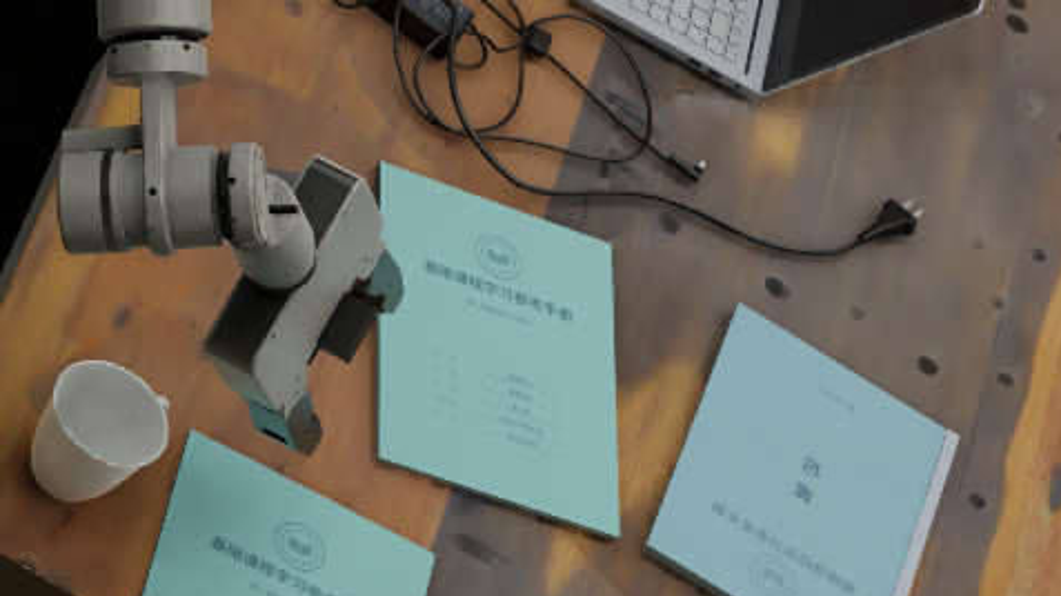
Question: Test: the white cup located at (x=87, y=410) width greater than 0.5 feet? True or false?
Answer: False

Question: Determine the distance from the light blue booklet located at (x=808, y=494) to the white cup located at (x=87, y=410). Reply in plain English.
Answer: They're about 2 feet apart.

